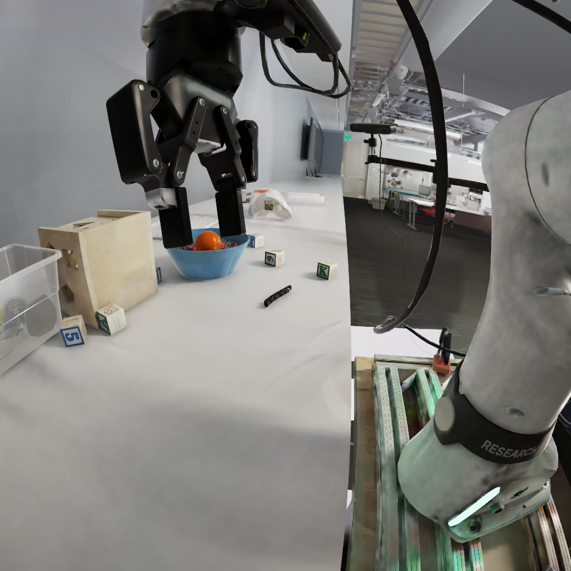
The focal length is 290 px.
The white bag seen at [269, 208] sits 107 cm from the camera.
The point at [162, 230] has a depth from the camera of 17 cm.
The camera is separated from the letter block seen at [329, 271] by 55 cm.
The distance of the white bag seen at [269, 208] from the point at [309, 269] is about 54 cm.
Ranking the point at [458, 371] and the paper roll seen at [309, 199] by depth, the farther comes out as the paper roll seen at [309, 199].
In the real scene, the paper roll seen at [309, 199] and the letter block seen at [329, 271] are separated by 104 cm, point to point.
